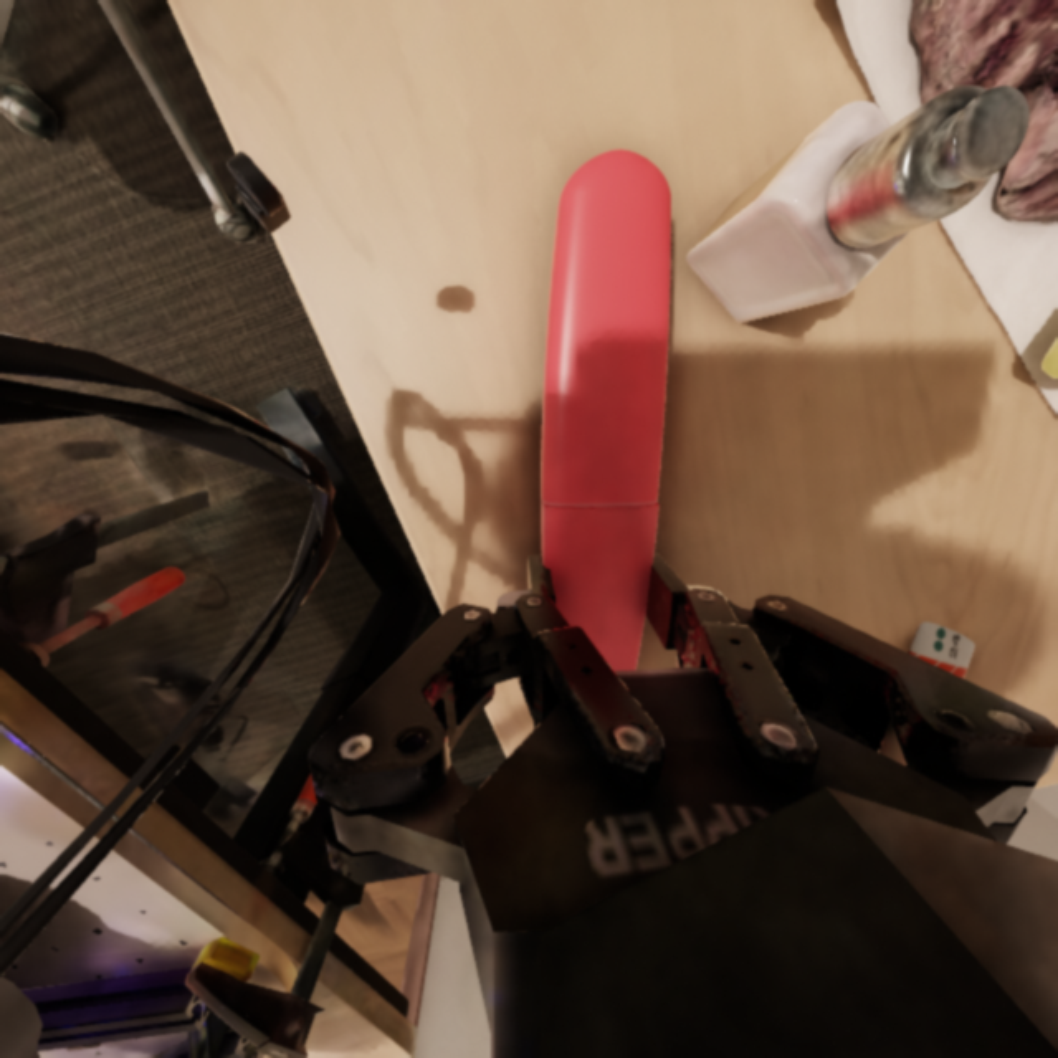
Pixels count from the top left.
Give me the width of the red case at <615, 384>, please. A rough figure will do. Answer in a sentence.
The width of the red case at <615, 384> is 4 cm.
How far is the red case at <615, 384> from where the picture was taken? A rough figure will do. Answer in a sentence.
Along the camera's viewing axis, the red case at <615, 384> is 13 cm out.
